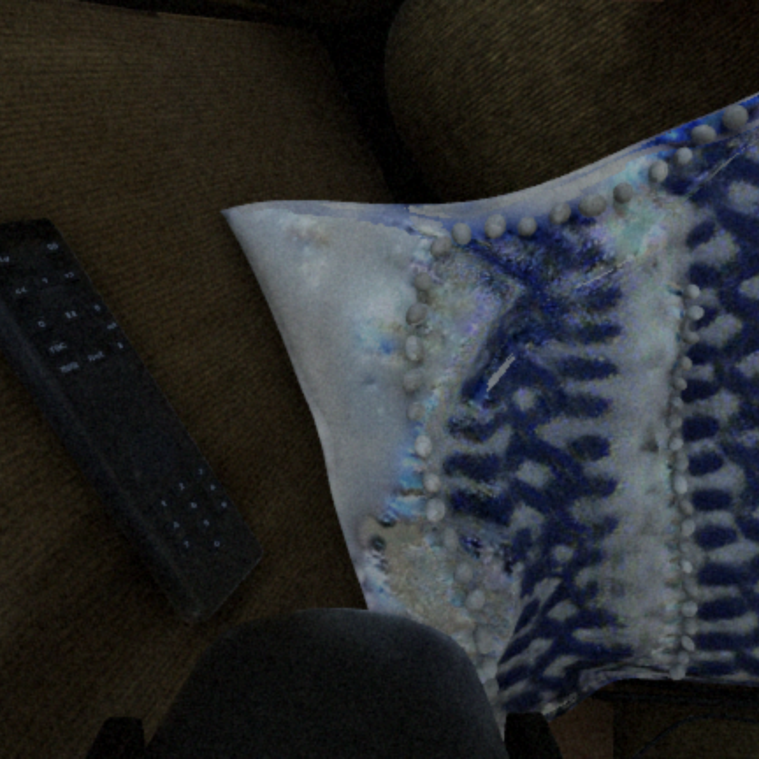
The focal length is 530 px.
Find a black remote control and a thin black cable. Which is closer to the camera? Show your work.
Black remote control: pixel (174, 524), depth ≈ 21.4 cm
Thin black cable: pixel (673, 687), depth ≈ 34.4 cm
Comparison: 21.4 < 34.4
Closer to the camera: black remote control
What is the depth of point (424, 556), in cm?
27.7
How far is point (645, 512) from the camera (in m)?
0.282
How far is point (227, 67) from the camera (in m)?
0.384
